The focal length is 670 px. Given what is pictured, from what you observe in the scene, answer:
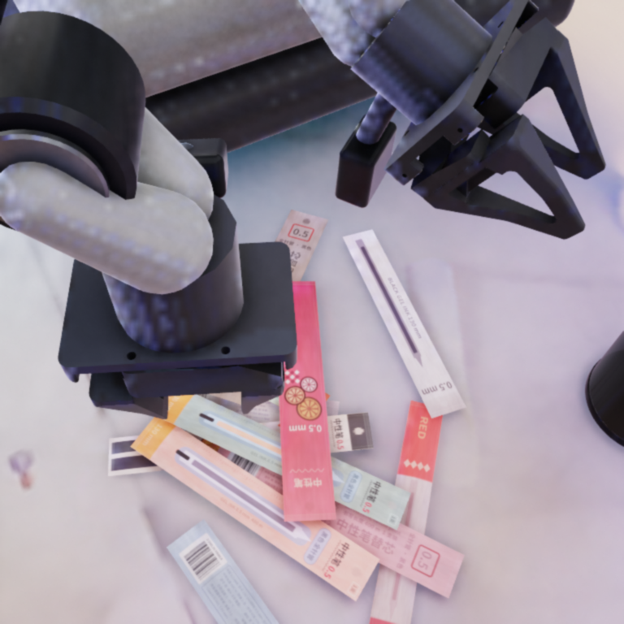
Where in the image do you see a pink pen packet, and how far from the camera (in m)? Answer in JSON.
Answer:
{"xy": [431, 565], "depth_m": 0.414}

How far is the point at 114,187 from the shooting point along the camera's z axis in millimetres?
214

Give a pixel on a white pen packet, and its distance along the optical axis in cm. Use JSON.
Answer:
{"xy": [383, 279], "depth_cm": 53.4}

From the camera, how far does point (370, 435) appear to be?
0.46m

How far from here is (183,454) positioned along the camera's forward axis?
1.452ft

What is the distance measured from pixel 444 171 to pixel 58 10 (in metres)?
0.27

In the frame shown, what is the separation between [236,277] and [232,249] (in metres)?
0.02

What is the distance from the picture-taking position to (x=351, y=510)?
0.43 m

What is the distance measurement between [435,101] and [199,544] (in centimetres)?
29.5

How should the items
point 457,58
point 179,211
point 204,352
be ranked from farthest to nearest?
point 457,58 → point 204,352 → point 179,211

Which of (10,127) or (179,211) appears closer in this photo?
(10,127)

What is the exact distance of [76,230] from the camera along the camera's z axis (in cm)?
20.7

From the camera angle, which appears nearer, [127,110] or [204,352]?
[127,110]

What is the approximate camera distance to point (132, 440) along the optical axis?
0.46m

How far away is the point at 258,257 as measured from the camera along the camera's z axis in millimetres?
320

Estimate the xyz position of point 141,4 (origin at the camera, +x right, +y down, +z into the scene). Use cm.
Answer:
(-11.0, -19.8, 43.3)

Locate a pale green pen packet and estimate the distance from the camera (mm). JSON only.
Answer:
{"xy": [223, 419], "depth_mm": 456}

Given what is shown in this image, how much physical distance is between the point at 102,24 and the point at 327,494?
33.0cm

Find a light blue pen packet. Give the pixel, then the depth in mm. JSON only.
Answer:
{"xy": [245, 603], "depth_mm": 403}

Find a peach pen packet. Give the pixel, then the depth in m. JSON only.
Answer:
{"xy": [336, 557], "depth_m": 0.413}

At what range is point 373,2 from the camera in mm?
315

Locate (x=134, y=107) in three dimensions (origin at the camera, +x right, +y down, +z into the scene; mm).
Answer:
(-58, -67, 222)
